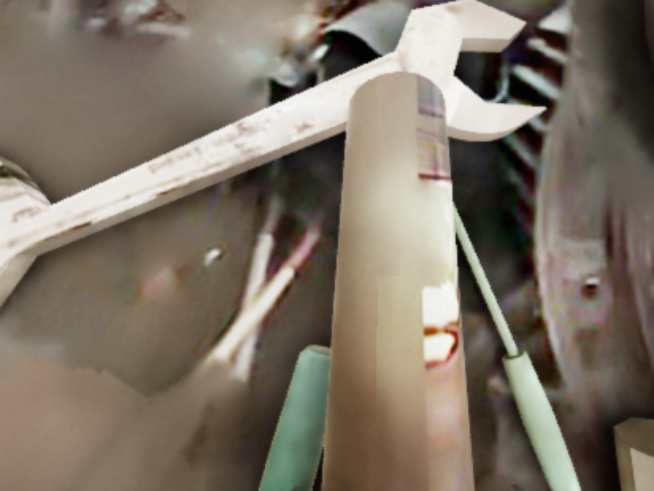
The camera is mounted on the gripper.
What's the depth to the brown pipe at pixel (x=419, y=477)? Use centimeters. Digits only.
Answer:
5.5
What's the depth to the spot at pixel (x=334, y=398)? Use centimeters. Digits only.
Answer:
7.1
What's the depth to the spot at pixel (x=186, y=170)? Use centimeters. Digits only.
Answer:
12.0
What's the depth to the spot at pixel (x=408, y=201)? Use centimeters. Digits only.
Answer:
7.4
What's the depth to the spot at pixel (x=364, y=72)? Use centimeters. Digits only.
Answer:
11.4
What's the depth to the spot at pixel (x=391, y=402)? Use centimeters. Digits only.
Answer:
6.0
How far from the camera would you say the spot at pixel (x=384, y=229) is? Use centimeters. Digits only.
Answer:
7.3
